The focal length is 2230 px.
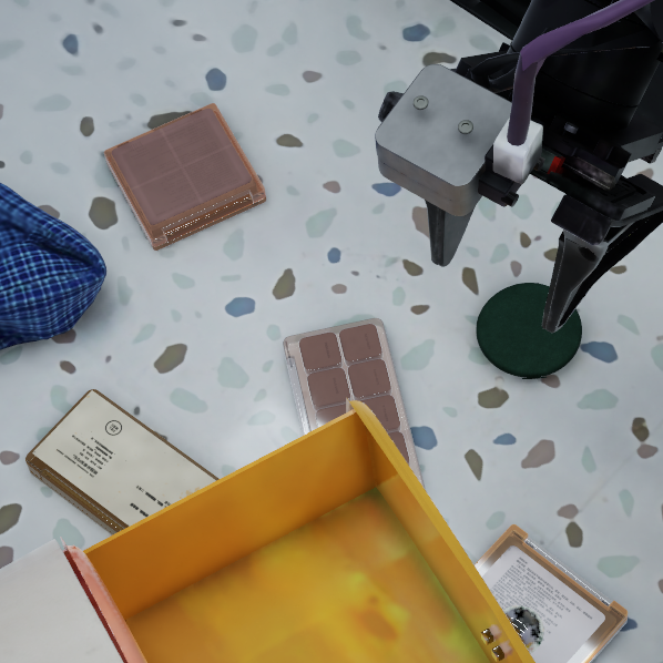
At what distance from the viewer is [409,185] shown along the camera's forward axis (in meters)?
0.835

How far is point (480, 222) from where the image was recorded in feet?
3.843

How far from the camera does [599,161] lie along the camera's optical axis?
0.856 m

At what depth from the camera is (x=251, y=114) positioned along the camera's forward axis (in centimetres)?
121.5

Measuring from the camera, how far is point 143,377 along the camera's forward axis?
3.734 feet

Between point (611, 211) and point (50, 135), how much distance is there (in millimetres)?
454

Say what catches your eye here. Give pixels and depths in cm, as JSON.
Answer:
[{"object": "brown compact", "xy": [171, 203], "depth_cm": 117.6}]

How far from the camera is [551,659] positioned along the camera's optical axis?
1.036 m

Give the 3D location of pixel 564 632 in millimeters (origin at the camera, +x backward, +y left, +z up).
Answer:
(-1042, -109, -141)

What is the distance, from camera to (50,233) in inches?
44.85

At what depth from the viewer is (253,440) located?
1116 millimetres

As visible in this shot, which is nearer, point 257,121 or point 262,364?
point 262,364

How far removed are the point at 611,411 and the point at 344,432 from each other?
223mm

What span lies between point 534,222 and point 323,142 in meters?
0.125

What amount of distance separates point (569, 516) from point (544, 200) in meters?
0.184

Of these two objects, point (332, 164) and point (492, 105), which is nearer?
point (492, 105)

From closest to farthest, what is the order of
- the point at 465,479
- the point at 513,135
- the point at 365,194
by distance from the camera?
the point at 513,135 < the point at 465,479 < the point at 365,194

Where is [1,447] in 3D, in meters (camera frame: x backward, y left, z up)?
(-1.123, 0.166, -0.058)
